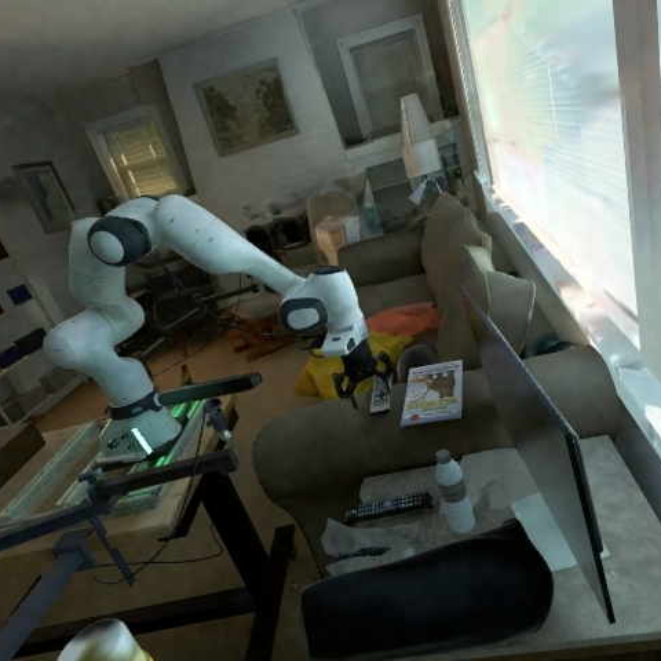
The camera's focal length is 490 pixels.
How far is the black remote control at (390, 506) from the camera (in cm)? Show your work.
True span: about 21.1 cm
Endpoints: (345, 516), (433, 498)
Apparent span = sqrt((433 - 345)^2 + (516 - 498)^2) = 90 px
Distance = focal length * true span / apparent span = 490 * 21.1 / 90 = 114.9 cm
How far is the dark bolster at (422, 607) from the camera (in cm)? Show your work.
True span: about 41.0 cm
Endpoints: (304, 646), (549, 566)
Apparent span = sqrt((549 - 304)^2 + (646 - 566)^2) = 258 px
Distance = focal length * true span / apparent span = 490 * 41.0 / 258 = 77.9 cm
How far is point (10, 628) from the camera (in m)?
0.930
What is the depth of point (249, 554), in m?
1.457
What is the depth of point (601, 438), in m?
1.185
